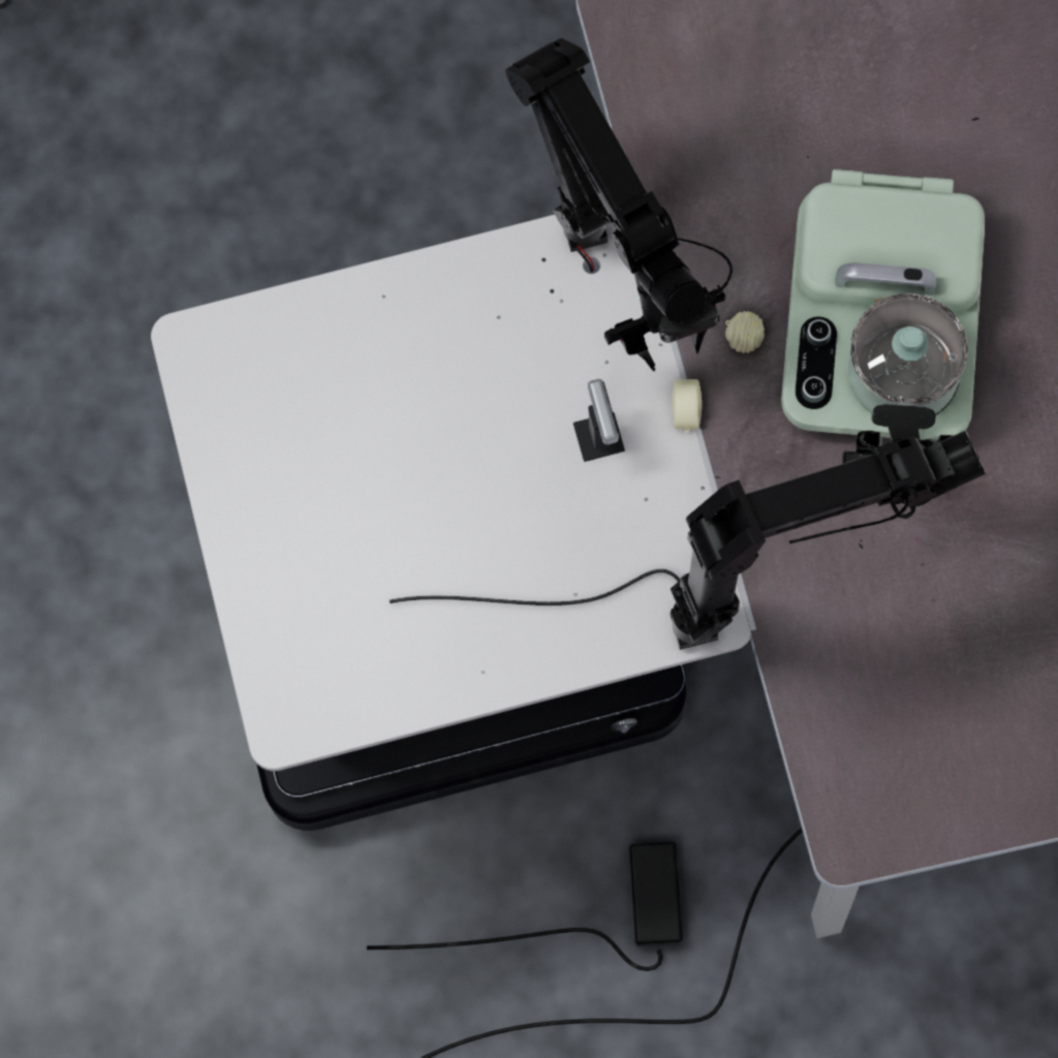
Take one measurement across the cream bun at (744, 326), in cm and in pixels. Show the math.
Physical size ≈ 5.8 cm
Edge pixels: (744, 311), (744, 352)
Size in the image = 352 - 311 = 41 px
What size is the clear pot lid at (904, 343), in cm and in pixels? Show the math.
Physical size ≈ 15.7 cm
Edge pixels: (868, 307), (949, 388)
Size in the image = √((949 - 868)² + (388 - 307)²) = 115 px
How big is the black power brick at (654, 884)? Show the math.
Physical size ≈ 16.1 cm
Edge pixels: (652, 843), (659, 945)
Size in the image = √((659 - 652)² + (945 - 843)²) = 102 px
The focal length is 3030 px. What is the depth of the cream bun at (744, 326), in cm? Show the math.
Depth = focal length · physical size / size in the image = 3030 · 5.8 / 41 = 428.6 cm
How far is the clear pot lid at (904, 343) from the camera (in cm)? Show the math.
Depth = focal length · physical size / size in the image = 3030 · 15.7 / 115 = 413.7 cm
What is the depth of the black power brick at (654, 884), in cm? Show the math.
Depth = focal length · physical size / size in the image = 3030 · 16.1 / 102 = 478.3 cm
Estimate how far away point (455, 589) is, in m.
4.183
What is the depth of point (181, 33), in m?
5.278
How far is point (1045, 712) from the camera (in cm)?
410.3
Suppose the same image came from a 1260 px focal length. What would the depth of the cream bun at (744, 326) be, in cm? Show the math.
Depth = focal length · physical size / size in the image = 1260 · 5.8 / 41 = 178.2 cm
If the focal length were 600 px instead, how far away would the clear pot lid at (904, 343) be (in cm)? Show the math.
Depth = focal length · physical size / size in the image = 600 · 15.7 / 115 = 81.9 cm
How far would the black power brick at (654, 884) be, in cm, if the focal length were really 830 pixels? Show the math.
Depth = focal length · physical size / size in the image = 830 · 16.1 / 102 = 131.0 cm
